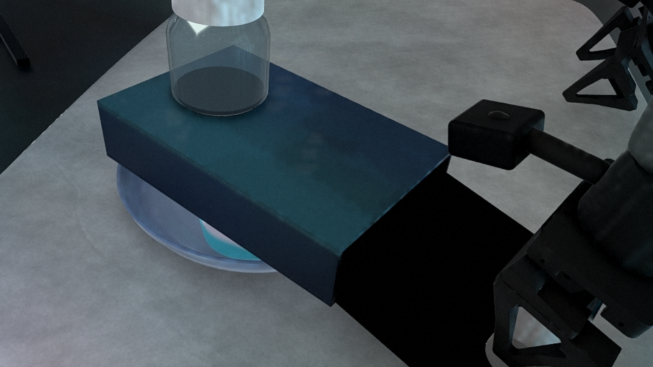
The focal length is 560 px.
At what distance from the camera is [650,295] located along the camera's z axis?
0.893 feet

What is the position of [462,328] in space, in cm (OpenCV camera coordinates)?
(9.3, 9.9, 38.3)

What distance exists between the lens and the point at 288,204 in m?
0.373

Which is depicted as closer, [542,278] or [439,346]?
[542,278]

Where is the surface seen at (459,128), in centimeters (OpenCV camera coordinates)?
(7.5, -3.1, 31.8)

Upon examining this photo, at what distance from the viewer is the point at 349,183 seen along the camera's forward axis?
1.302ft

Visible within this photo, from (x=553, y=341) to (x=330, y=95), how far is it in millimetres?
263

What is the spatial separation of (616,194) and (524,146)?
2.20 inches

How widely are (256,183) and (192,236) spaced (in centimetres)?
12.9

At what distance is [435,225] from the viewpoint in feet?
1.465

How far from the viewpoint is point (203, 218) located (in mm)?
430

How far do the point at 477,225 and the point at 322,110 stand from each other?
15.6 cm

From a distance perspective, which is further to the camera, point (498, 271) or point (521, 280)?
point (498, 271)

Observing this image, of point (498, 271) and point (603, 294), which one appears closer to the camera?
point (603, 294)

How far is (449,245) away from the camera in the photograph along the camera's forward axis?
435mm

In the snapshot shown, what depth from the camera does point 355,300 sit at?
369 millimetres

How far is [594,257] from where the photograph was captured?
0.918 ft
